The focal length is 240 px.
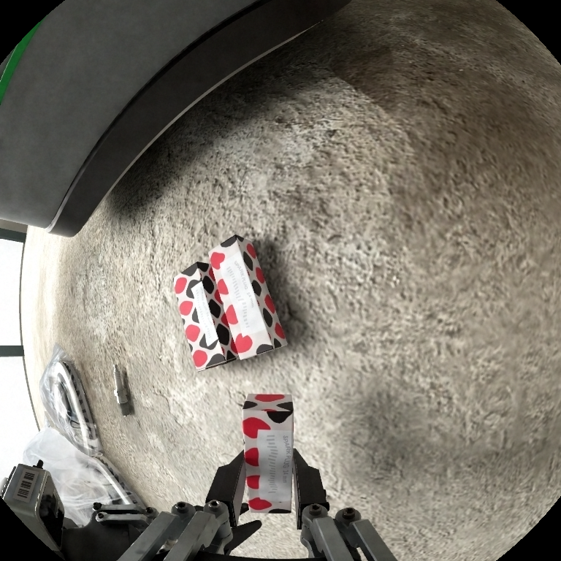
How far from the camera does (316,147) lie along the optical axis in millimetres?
180

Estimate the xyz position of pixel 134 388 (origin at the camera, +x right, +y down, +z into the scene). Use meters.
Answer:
(-0.193, 0.143, 0.260)

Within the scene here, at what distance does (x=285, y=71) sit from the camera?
204 mm

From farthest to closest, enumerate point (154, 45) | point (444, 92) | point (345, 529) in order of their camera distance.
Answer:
point (444, 92), point (154, 45), point (345, 529)

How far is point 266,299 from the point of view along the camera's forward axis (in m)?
0.175

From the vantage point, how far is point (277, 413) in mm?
113

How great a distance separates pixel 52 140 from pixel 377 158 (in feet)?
0.920

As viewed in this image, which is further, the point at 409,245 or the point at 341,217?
the point at 341,217

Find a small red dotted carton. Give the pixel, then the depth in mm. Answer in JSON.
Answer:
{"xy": [262, 483], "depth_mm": 108}

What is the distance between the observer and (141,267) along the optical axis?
10.43 inches

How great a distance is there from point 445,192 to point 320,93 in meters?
0.149

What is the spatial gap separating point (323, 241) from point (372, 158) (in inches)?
2.98

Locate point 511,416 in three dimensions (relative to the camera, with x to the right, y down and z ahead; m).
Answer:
(0.163, 0.096, 0.096)

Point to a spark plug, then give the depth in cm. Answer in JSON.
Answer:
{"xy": [124, 406], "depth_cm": 25.6}

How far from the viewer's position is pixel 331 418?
155 mm

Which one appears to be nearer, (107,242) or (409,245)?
(409,245)

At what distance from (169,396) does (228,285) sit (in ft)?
0.521

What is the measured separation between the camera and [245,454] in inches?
4.36

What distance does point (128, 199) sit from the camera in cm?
30.4
